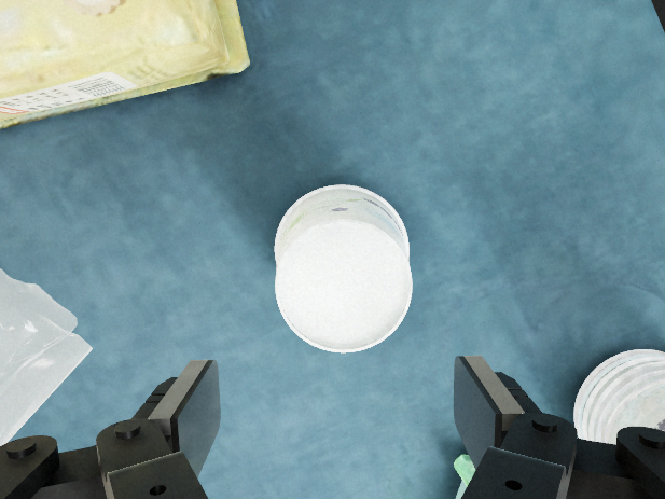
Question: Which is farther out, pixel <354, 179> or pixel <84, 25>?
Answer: pixel <354, 179>

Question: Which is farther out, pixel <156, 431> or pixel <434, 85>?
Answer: pixel <434, 85>

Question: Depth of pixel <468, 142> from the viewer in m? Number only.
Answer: 0.270

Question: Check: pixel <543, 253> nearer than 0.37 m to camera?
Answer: yes

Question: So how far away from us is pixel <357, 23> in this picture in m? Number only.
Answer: 0.261

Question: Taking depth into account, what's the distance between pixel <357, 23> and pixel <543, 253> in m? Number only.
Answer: 0.157

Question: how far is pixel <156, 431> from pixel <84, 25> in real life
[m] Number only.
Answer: 0.181

